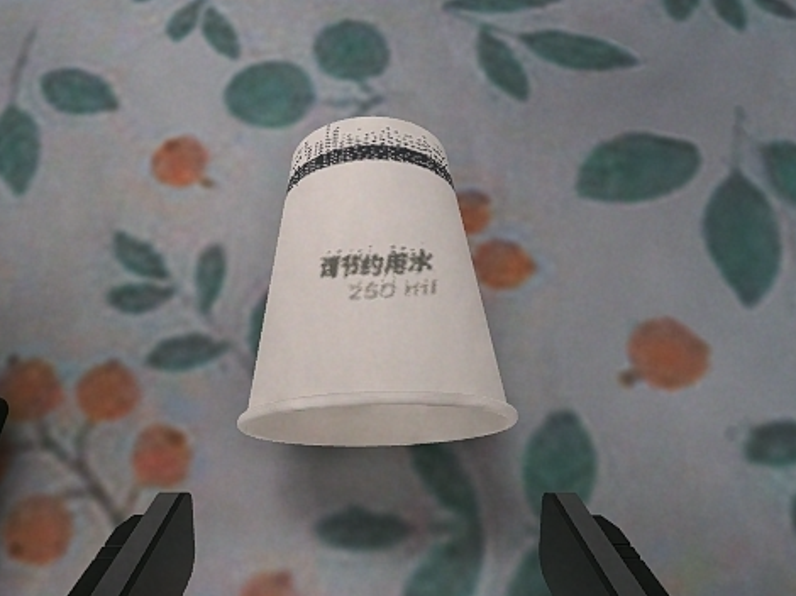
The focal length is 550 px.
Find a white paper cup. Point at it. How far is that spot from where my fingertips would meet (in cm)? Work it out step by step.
Where the fingertips would meet: at (366, 511), depth ~ 14.1 cm
White paper cup: at (412, 371), depth ~ 12.3 cm
Forward = object depth - fingertip depth = 12.3 - 14.1 = -1.8 cm
Right of the fingertips ~ 1.0 cm
Down from the fingertips ~ -3.9 cm
Straight-line distance = sqrt(forward**2 + right**2 + down**2) = sqrt((-1.8)**2 + 1.0**2 + (-3.9)**2) = 4.4 cm
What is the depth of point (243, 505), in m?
0.18
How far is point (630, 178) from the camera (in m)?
0.21
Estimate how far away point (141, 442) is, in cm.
18.6
